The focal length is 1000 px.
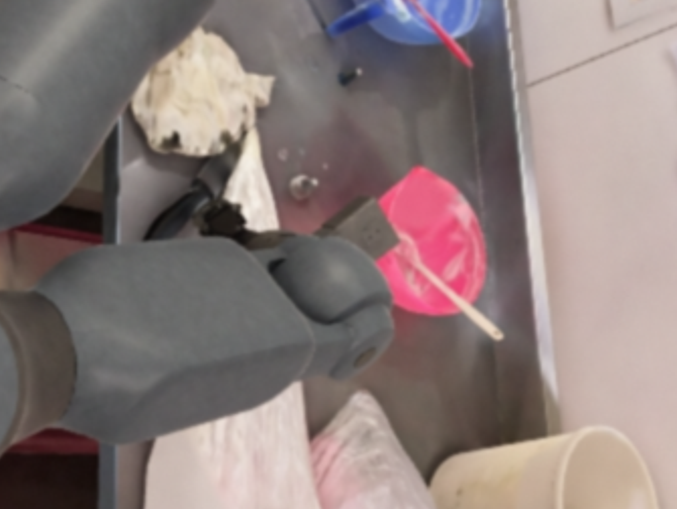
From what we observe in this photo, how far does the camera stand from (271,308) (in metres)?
0.591

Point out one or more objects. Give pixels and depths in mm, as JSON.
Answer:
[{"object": "cream plastic container", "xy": [558, 487], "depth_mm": 1049}]

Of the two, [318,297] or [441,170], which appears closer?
[318,297]

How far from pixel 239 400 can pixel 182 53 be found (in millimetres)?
570

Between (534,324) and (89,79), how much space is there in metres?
0.908

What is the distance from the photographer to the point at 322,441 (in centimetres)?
108.8

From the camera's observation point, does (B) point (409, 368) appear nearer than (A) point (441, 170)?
Yes

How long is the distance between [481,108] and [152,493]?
2.462ft

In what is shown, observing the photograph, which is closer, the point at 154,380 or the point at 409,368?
the point at 154,380

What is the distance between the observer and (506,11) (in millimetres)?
1410

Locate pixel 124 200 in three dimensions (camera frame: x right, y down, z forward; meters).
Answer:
(-0.214, -0.054, 0.996)

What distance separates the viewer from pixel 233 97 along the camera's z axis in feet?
3.565

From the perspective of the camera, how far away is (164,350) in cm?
50.9

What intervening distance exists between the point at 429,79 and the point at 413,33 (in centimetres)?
14.1

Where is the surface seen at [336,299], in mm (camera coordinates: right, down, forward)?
(-1, 30, 656)

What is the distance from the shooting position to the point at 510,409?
1.316 meters

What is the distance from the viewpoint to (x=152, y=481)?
3.068 feet

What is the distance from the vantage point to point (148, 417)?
0.522 meters
